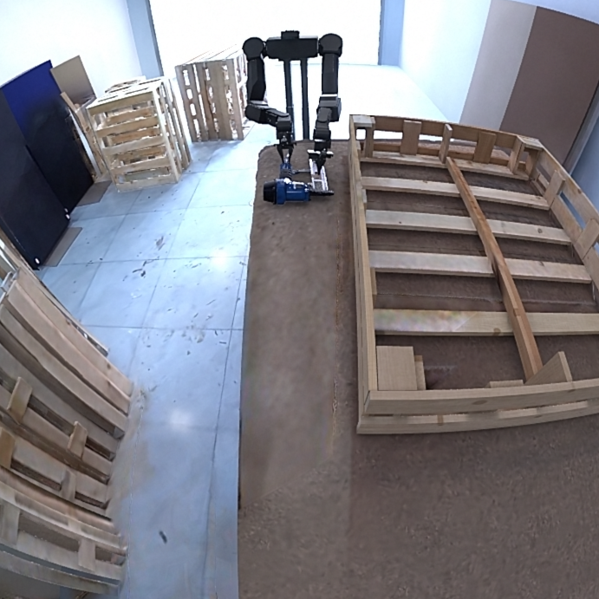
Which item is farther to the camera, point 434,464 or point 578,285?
point 578,285

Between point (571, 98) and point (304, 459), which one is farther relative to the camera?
point (571, 98)

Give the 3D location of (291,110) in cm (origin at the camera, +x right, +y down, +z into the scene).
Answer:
(-5.1, -111.6, 178.0)

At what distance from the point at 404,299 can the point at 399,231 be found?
12.24 inches

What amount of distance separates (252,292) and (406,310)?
45.6 centimetres

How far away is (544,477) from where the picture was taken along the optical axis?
23.91 inches

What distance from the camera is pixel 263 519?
0.63 meters

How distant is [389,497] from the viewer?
0.64 meters

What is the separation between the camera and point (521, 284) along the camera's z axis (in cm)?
98.8

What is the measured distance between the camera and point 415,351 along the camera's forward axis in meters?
0.87

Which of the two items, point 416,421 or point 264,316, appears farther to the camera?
point 264,316

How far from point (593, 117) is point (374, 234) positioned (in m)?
1.78

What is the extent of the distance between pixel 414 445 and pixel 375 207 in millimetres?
889

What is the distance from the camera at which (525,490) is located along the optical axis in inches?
23.57

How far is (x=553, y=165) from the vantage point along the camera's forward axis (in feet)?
3.75

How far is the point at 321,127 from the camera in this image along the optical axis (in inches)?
48.73

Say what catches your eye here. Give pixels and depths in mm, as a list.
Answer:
- blue nail gun [286, 187]: 1228 mm

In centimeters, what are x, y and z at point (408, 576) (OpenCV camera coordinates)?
(22.7, 59.1, 52.2)
